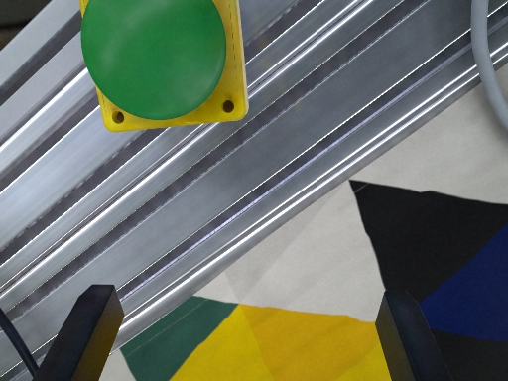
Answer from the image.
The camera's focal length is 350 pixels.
how far do the fingers have to go forward to get to the grey cord near 482,61
I need it in centimeters. Answer: approximately 14.3 cm
how far do the fingers have to go forward to get to the spot at 407,2
I need it in centimeters. Answer: approximately 18.2 cm
how far do the fingers have to go forward to get to the spot at 389,85
I need it in centimeters. Answer: approximately 15.7 cm
how far do the fingers have to go forward to get to the spot at 45,327
I need it in centimeters. Answer: approximately 10.2 cm
Would a move to the left bring the gripper in line with the grey cord near 482,61? Reply YES or NO. Answer: NO
